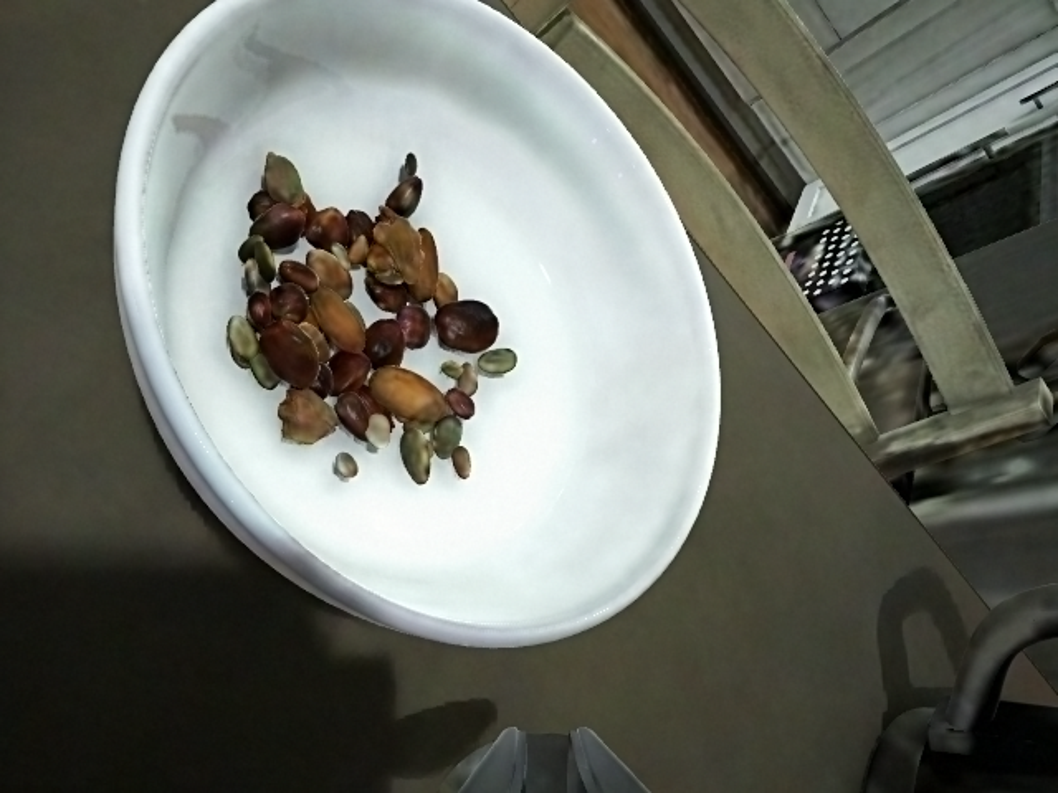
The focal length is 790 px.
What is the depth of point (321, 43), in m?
0.194
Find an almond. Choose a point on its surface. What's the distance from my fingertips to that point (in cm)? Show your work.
Where the fingertips would meet: pixel (544, 752), depth ~ 10.5 cm
Almond: pixel (323, 303), depth ~ 20.6 cm
Forward = object depth - fingertip depth = 20.6 - 10.5 = 10.1 cm
Right of the fingertips ~ -5.6 cm
Down from the fingertips ~ -7.1 cm
Distance = sqrt(forward**2 + right**2 + down**2) = sqrt(10.1**2 + (-5.6)**2 + (-7.1)**2) = 13.6 cm
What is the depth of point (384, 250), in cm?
22.0
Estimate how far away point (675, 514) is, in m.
0.208
